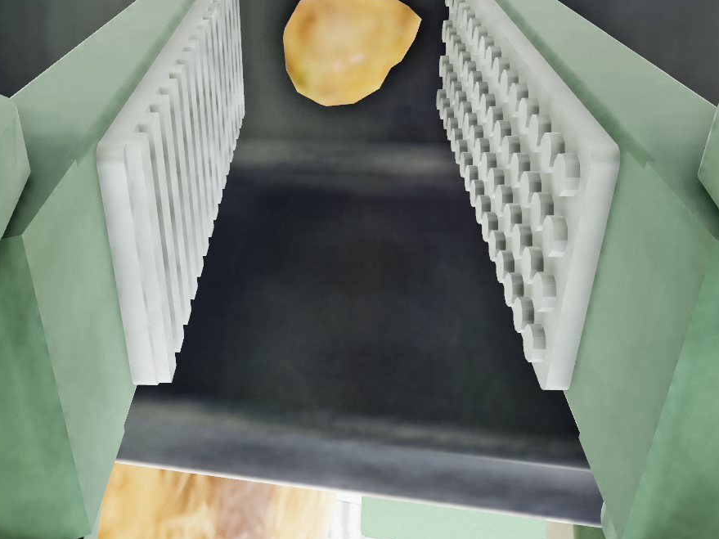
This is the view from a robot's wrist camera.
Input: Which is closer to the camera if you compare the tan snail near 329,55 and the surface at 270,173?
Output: The tan snail near 329,55 is closer.
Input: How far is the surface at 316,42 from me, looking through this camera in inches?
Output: Estimated at 4.5 inches.
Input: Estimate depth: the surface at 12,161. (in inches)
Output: The depth is 1.6 inches.
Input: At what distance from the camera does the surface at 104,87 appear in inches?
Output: Depth: 2.3 inches.
